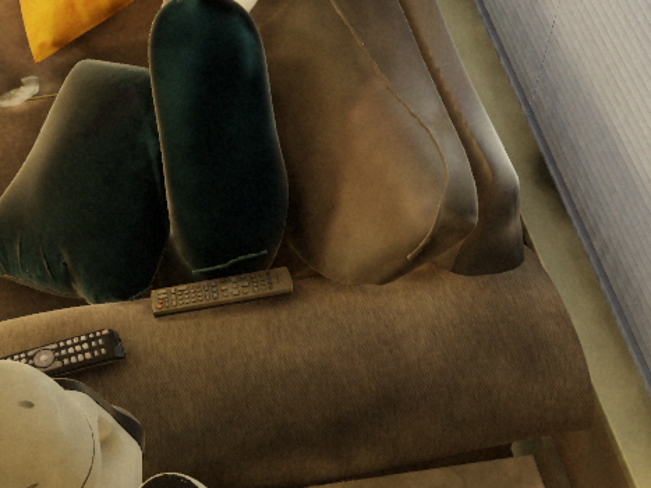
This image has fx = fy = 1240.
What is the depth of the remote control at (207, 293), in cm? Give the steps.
Physical size: about 19.1 cm
Endpoints: (152, 303), (291, 280)
Apparent size = sqrt((291 - 152)^2 + (303 - 280)^2) = 141 px
Distance = focal length * physical size / apparent size = 1240 * 19.1 / 141 = 168.0 cm
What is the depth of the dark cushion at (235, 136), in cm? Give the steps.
Physical size: about 16.5 cm
Endpoints: (160, 140), (277, 135)
Apparent size = sqrt((277 - 160)^2 + (140 - 135)^2) = 117 px
Distance = focal length * physical size / apparent size = 1240 * 16.5 / 117 = 174.9 cm
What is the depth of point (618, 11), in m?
1.671
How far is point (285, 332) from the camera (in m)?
1.640
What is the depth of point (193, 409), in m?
1.597
